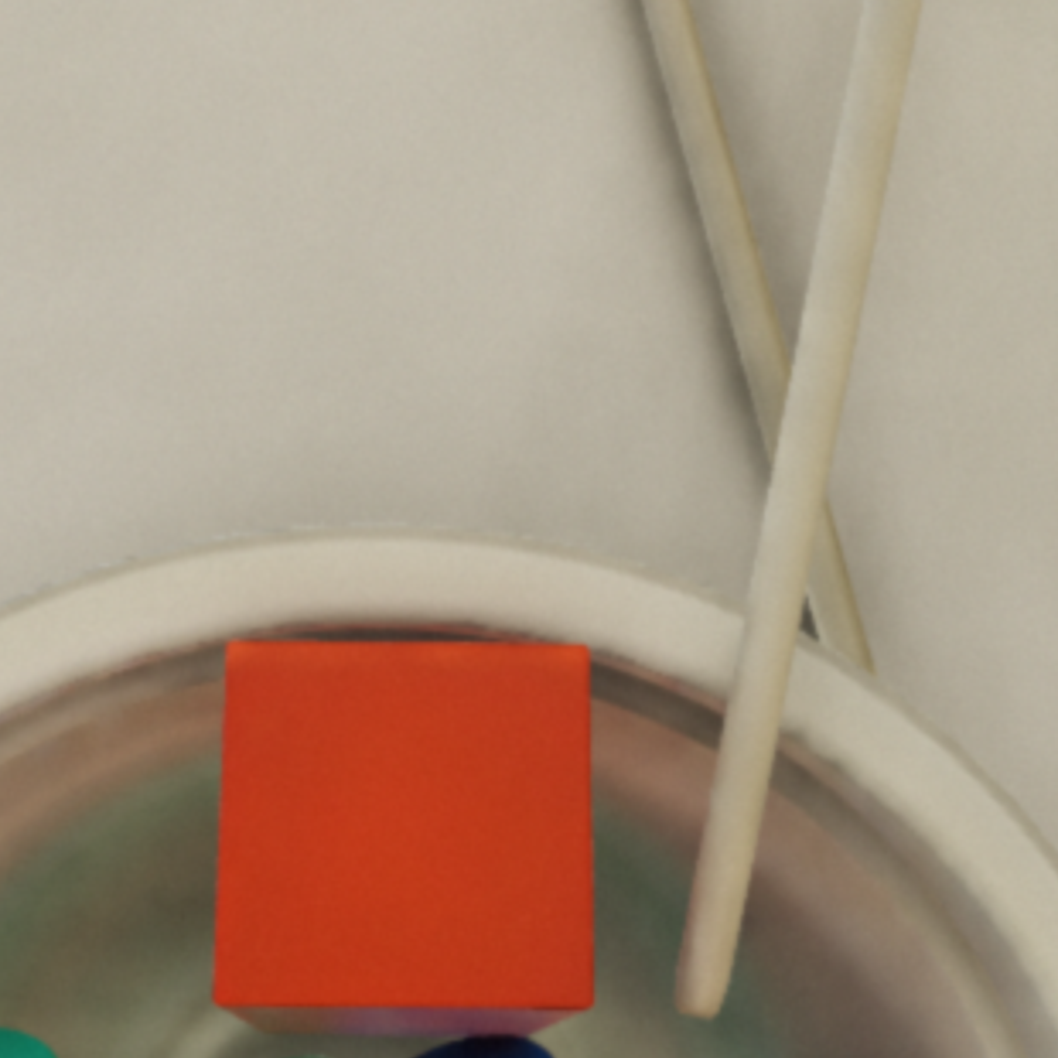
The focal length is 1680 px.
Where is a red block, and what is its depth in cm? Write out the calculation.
Pixel: (390, 759)
Endpoints: (218, 839), (590, 839)
Apparent size = 590 - 218 = 372 px
Physical size ≈ 2.9 cm
Distance from the camera = focal length × physical size / apparent size = 1680 × 2.9 / 372 = 13.1 cm
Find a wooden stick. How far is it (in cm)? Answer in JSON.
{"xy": [721, 168], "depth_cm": 19.3}
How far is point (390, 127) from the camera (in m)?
0.195
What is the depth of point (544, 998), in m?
0.128
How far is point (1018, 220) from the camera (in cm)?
20.2
